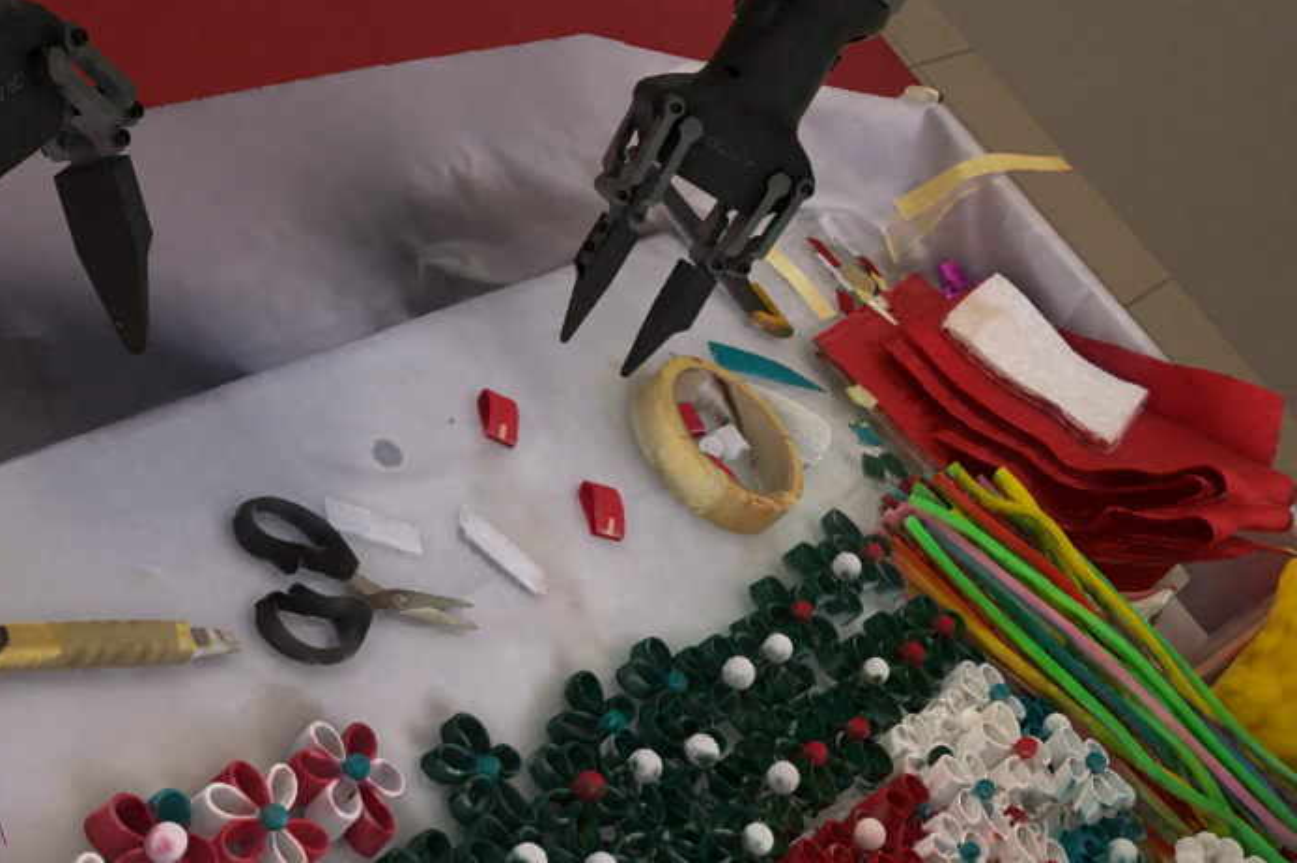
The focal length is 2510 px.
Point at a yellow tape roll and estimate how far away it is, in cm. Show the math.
Pixel: (759, 509)
Edges: (653, 373), (781, 517)
Size in the image = sqrt((781 - 653)**2 + (517 - 373)**2) = 193 px
Physical size ~ 9.1 cm
Distance from the camera = focal length * physical size / size in the image = 2510 * 9.1 / 193 = 118.3 cm
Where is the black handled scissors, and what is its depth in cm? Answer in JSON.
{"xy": [314, 606], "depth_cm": 93.6}
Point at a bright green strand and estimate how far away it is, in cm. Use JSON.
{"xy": [1008, 561], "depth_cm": 125.6}
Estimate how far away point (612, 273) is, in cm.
111.5
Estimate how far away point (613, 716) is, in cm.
100.3
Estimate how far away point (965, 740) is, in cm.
115.2
